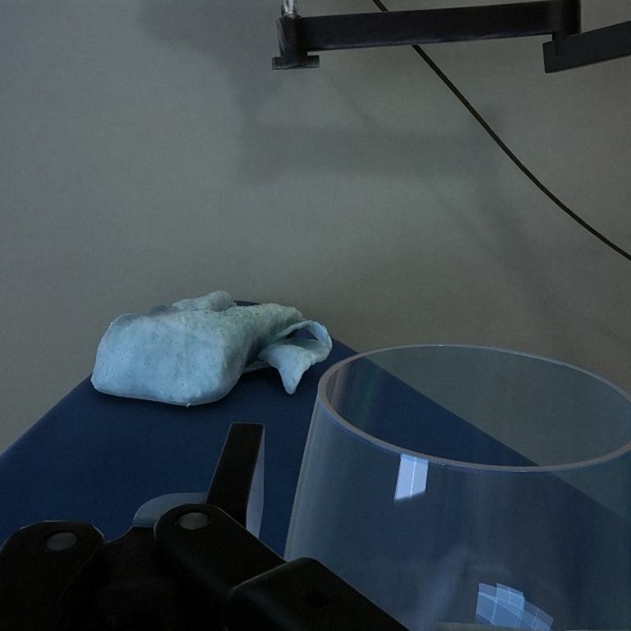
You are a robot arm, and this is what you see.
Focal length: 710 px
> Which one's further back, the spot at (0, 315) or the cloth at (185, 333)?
spot at (0, 315)
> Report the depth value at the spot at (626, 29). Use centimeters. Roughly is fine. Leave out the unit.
55
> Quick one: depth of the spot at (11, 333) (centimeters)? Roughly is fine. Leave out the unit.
67
